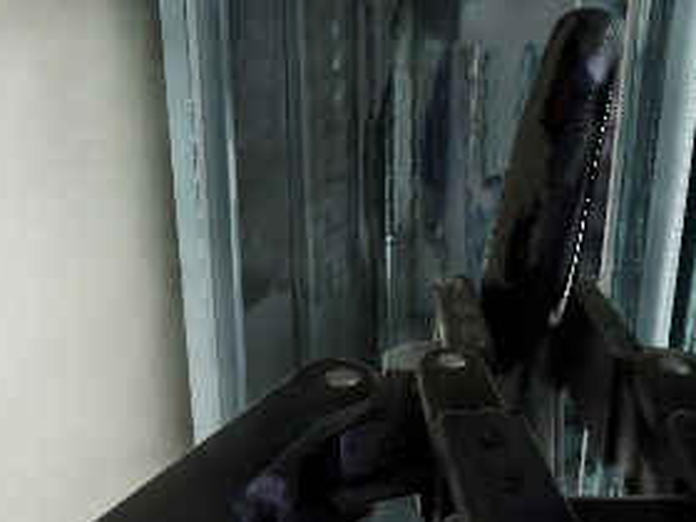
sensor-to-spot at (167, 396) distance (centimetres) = 33.4
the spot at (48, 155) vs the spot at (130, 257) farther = spot at (130, 257)
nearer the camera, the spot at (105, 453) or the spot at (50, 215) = spot at (50, 215)
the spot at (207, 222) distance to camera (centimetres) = 26.2
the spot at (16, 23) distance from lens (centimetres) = 23.4
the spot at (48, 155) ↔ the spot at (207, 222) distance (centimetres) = 5.9
